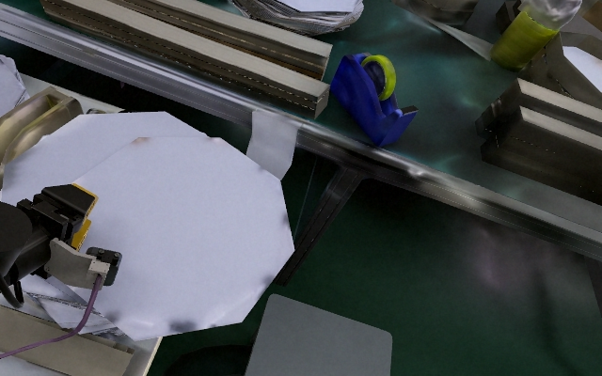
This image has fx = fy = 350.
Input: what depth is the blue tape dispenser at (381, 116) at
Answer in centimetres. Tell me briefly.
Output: About 74.6 cm from the camera.
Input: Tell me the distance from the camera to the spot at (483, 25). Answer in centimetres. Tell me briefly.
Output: 129.6 cm or so.
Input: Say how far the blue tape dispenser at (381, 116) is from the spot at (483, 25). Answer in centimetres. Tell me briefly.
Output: Looks like 86.5 cm.
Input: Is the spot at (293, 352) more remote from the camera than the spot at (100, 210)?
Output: Yes.
